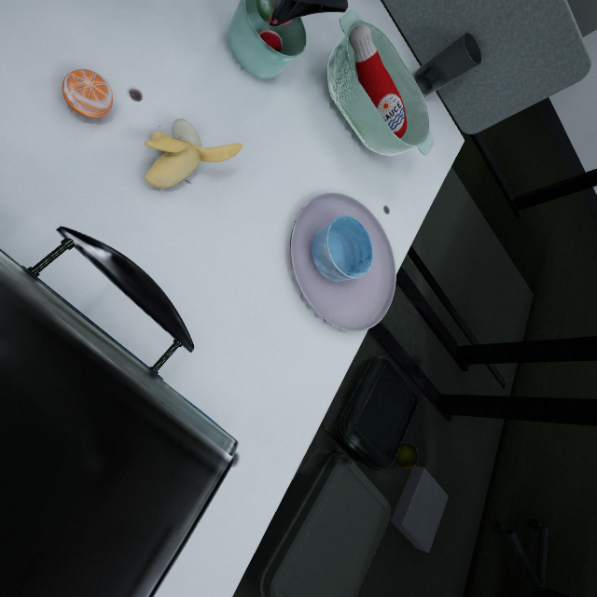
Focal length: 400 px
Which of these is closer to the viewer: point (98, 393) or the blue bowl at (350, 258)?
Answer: point (98, 393)
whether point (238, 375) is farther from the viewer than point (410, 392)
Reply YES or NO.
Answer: NO
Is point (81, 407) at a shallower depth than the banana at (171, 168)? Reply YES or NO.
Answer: YES
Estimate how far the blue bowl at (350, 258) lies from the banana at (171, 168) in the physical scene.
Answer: 37.1 centimeters
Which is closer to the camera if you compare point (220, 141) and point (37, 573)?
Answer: point (37, 573)
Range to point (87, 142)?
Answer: 52.1 centimeters
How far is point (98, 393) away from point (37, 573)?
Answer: 11.6 centimeters
